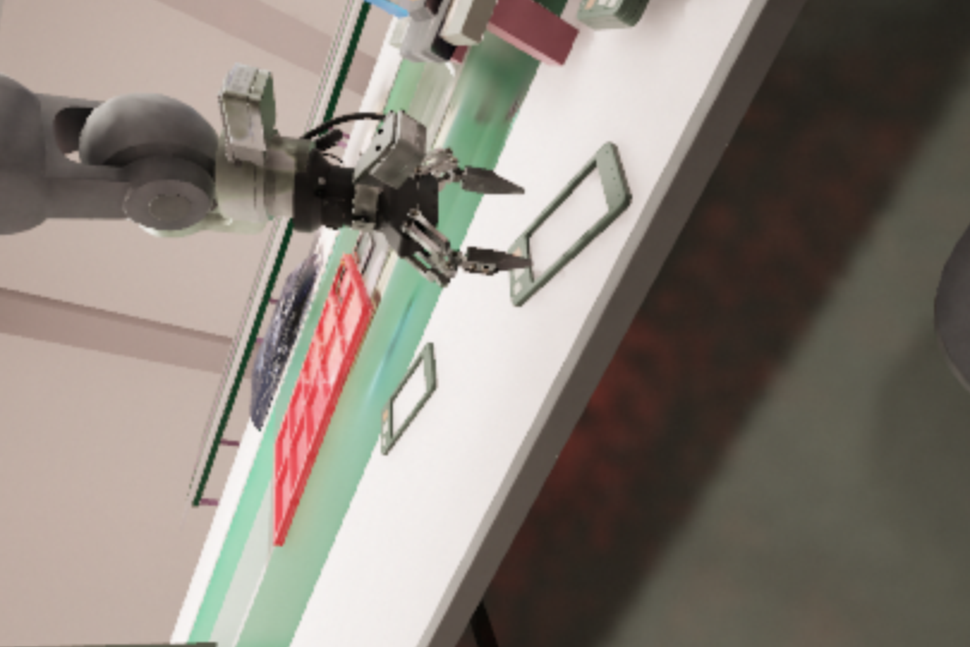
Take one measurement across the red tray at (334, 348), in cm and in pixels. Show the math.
Actual size ~ 58.3 cm
Edge pixels: (273, 515), (360, 276)
Size in pixels = sqrt((360 - 273)**2 + (515 - 276)**2) = 254 px
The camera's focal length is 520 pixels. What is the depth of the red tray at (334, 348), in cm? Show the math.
Distance = focal length * actual size / size in pixels = 520 * 58.3 / 254 = 119.4 cm
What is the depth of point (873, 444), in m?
0.883
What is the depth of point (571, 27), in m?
0.562
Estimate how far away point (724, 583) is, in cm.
103.8
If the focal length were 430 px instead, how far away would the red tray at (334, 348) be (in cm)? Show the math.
Distance = focal length * actual size / size in pixels = 430 * 58.3 / 254 = 98.7 cm
